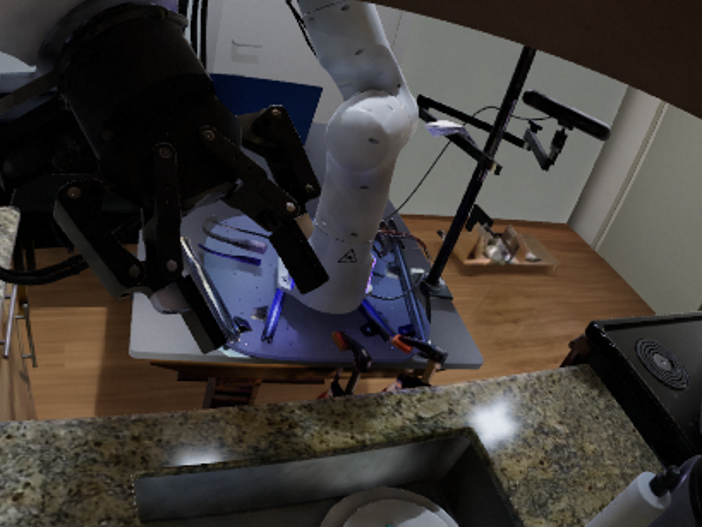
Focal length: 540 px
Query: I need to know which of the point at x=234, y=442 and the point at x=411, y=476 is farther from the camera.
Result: the point at x=411, y=476
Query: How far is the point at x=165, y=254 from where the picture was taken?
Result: ~24.1 centimetres
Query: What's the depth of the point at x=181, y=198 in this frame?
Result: ~25.6 centimetres
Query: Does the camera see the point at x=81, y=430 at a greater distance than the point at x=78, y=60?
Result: yes
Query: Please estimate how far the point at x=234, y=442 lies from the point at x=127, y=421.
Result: ~14.9 centimetres
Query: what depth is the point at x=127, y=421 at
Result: ~66.2 centimetres
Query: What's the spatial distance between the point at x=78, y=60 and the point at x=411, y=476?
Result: ~83.0 centimetres
